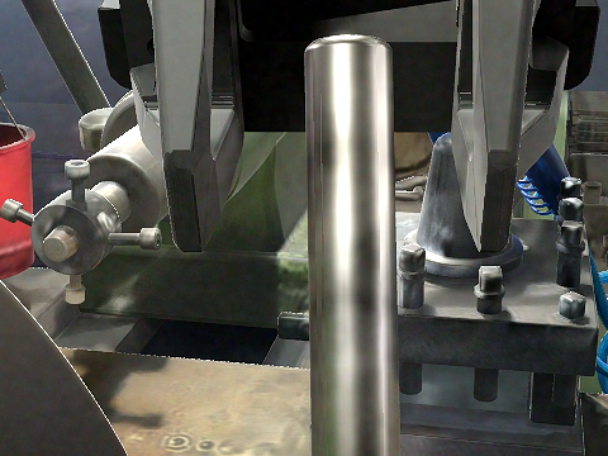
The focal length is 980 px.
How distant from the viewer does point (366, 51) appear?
11.0 cm

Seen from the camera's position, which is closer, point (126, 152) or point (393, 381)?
point (393, 381)

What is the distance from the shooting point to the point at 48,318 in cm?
98.2

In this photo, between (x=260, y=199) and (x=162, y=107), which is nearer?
(x=162, y=107)

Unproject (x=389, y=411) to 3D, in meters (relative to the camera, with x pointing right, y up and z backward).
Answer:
(0.010, -0.021, -0.110)

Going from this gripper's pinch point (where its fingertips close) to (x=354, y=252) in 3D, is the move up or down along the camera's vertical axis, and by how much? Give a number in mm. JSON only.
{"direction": "up", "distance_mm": 31}

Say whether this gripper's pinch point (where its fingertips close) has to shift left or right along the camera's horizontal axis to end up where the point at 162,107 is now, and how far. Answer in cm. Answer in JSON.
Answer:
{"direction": "left", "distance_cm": 2.4}

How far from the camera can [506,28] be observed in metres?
0.124

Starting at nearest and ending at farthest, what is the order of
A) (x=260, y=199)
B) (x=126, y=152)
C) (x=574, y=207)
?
(x=574, y=207) → (x=126, y=152) → (x=260, y=199)

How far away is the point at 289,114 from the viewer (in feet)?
0.644

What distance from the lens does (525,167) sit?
161mm

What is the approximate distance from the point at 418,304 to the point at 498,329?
4.0cm

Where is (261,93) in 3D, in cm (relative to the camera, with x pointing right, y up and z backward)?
(-0.8, 2.7, -19.4)

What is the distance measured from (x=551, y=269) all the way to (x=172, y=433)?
294mm

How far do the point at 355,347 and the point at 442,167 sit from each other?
0.390 m

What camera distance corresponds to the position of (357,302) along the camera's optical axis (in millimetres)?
109

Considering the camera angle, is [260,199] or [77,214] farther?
[260,199]

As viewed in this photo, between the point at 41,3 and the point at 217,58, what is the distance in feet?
2.420

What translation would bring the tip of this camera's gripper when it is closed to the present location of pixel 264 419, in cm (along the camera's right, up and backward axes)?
(-3.4, -9.9, -56.5)

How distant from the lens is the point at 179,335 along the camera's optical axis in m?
1.274

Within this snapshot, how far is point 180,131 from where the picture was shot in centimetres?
11.8

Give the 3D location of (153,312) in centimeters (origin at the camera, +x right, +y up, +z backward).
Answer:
(-15.7, -8.8, -102.8)

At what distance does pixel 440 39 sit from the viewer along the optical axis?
186 millimetres

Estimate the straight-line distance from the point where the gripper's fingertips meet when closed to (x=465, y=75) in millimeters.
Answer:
87

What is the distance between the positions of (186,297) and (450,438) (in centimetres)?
56.5

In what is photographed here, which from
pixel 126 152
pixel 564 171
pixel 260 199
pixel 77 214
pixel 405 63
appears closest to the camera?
pixel 405 63

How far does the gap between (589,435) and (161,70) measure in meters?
0.587
